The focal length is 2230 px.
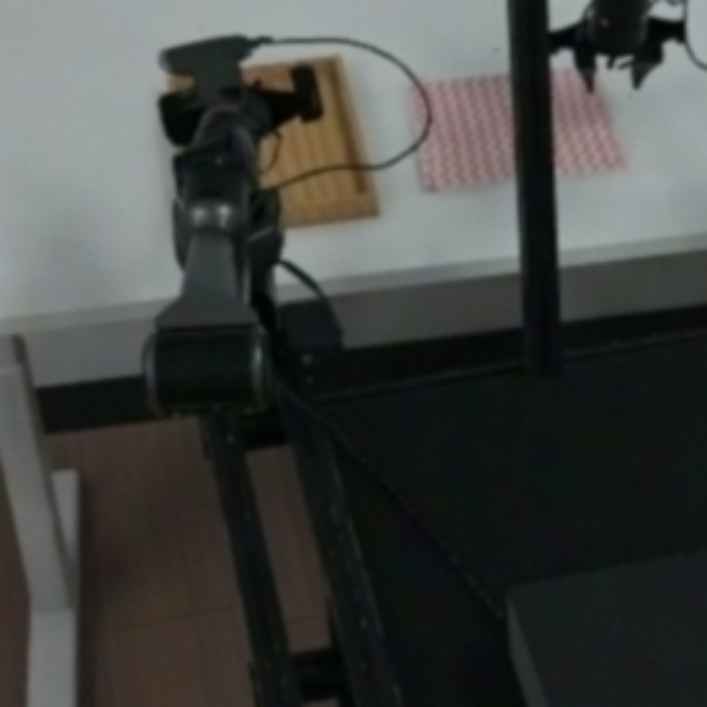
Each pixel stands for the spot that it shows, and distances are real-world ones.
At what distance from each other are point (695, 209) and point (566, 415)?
342mm

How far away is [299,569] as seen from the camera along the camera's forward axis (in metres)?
3.005

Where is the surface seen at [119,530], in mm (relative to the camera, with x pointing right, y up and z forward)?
(-322, -244, 3103)

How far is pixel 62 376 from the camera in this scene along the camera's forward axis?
10.679 feet

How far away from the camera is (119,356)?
3.244 meters

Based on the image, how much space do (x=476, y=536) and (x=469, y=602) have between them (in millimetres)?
84

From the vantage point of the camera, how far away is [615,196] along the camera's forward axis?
2.288 meters

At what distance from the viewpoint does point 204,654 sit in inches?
113.62

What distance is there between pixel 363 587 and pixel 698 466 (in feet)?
1.089

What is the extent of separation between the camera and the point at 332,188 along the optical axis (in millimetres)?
2331

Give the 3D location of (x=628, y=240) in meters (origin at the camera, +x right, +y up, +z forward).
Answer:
(0.274, 0.113, 2.219)

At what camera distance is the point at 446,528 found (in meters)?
1.911

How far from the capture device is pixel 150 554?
10.031 feet

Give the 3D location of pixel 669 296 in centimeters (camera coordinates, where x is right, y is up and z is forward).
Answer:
(46.6, 8.3, 327.9)

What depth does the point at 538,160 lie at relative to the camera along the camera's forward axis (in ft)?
6.378
